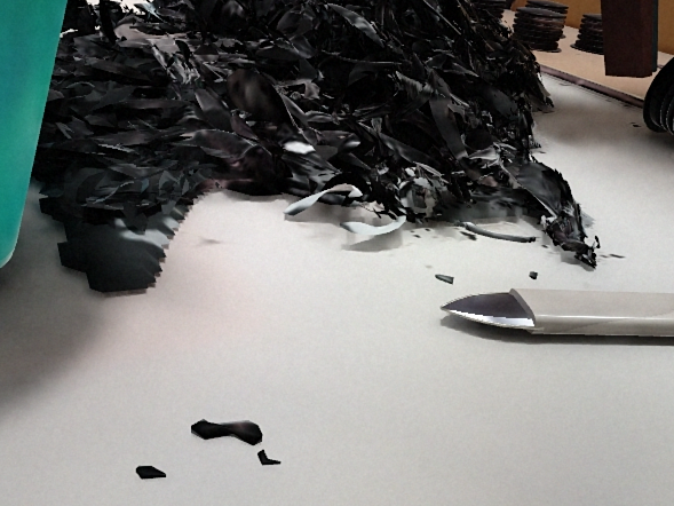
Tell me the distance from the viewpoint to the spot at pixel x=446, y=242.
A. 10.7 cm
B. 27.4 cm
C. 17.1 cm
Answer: C. 17.1 cm
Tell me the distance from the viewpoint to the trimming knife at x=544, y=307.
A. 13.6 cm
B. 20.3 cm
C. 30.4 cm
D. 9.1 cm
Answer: A. 13.6 cm
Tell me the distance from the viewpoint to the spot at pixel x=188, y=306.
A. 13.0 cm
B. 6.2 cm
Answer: A. 13.0 cm
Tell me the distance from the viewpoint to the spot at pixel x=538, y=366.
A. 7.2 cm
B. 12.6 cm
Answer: B. 12.6 cm
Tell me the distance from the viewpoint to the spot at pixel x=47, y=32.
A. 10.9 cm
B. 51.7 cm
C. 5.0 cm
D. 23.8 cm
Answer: A. 10.9 cm
